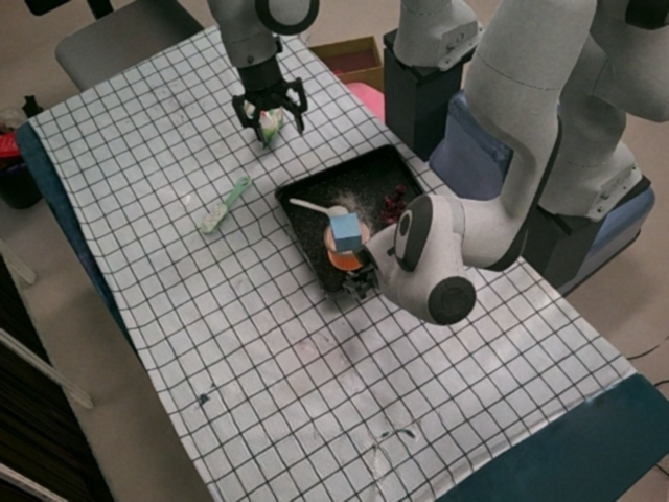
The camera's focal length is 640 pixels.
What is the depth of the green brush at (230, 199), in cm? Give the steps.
Actual size ≈ 16.2 cm
Edges: (202, 233), (249, 178)
Size in the image = √((249 - 202)² + (233 - 178)²) = 72 px
Depth = focal length · actual size / size in the image = 640 · 16.2 / 72 = 144.0 cm
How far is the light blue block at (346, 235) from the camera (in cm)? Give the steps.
Actual size ≈ 6.8 cm
Edges: (343, 214), (349, 250)
Size in the image = √((349 - 343)² + (250 - 214)²) = 36 px
Depth = focal length · actual size / size in the image = 640 · 6.8 / 36 = 120.9 cm
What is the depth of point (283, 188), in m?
1.34
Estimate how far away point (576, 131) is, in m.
1.10
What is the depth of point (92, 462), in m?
1.57
